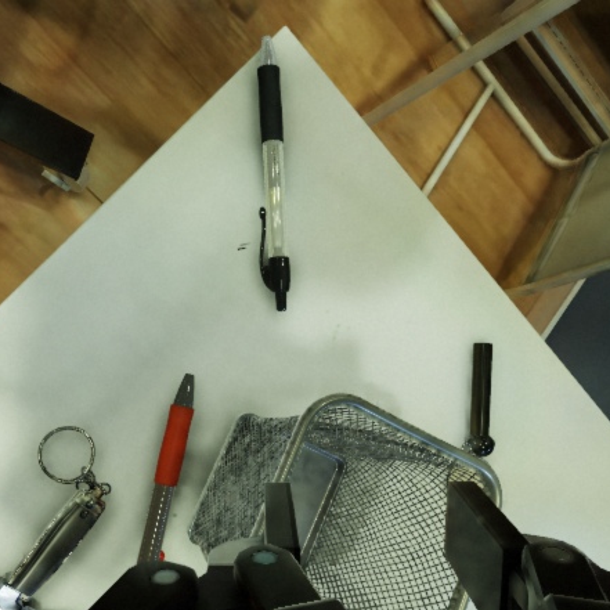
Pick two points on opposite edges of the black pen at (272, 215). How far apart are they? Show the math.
Physical size ≈ 14.3 cm
Edge pixels: (265, 36), (277, 312)
Size in pixels = sqrt((277 - 265)^2 + (312 - 36)^2) = 276 px
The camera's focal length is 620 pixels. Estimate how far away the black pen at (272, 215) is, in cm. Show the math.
Depth = focal length * physical size / size in pixels = 620 * 14.3 / 276 = 32.1 cm
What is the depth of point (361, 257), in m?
0.354
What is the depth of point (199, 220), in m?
0.318
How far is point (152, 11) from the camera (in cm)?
104.6
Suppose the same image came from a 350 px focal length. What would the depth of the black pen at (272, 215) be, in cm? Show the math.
Depth = focal length * physical size / size in pixels = 350 * 14.3 / 276 = 18.1 cm
